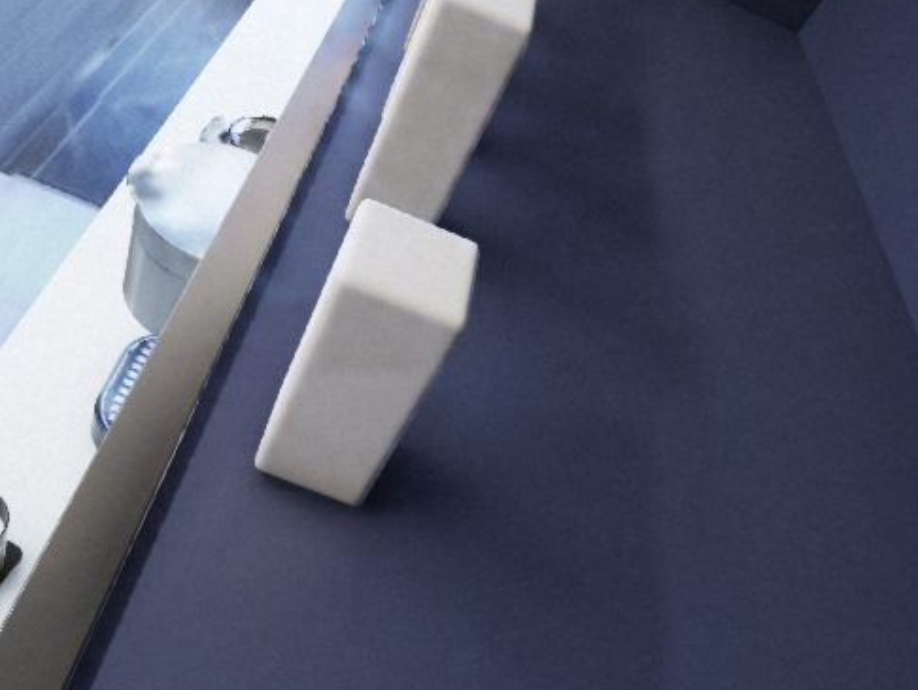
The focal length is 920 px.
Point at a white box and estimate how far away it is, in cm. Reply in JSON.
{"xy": [374, 339], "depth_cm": 22.2}
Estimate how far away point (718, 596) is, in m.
0.30
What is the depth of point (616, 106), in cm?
52.7
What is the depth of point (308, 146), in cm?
38.0
